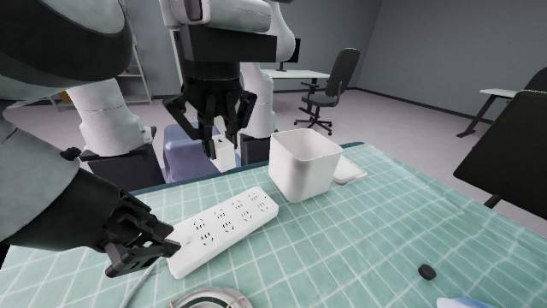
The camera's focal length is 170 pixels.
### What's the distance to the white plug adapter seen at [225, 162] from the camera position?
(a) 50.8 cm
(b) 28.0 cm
b

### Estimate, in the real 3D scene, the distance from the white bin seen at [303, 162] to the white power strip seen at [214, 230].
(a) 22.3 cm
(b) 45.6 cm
a

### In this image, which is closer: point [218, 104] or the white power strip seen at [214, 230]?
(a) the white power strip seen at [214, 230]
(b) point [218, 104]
b

